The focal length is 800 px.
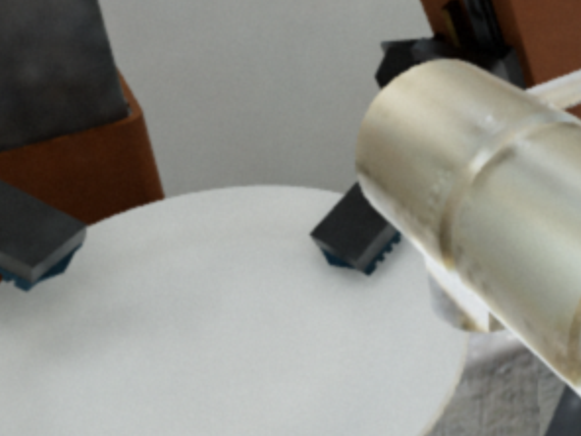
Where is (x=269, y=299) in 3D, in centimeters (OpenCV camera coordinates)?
(-0.6, 2.5, 25.6)

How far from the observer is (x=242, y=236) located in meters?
0.28

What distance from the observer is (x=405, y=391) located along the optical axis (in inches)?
8.16

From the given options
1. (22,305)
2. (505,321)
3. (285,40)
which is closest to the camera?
(505,321)

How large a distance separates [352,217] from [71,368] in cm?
9.3

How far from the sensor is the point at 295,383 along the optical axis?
0.23 meters

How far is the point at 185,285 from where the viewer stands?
0.27m

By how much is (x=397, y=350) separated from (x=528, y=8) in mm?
114

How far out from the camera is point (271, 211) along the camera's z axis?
0.941 ft

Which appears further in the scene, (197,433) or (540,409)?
(540,409)

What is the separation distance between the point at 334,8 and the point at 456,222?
1.23m

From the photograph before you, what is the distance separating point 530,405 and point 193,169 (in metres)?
0.96

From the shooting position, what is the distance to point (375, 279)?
25.3 cm

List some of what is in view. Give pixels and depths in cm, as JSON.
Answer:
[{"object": "white plate", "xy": [254, 348], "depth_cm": 23.9}]

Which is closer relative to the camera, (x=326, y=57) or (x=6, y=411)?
(x=6, y=411)

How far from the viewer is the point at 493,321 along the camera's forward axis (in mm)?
102

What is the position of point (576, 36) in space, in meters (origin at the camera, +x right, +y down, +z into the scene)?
(0.100, -0.063, 0.264)

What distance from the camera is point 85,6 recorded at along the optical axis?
53.4 centimetres
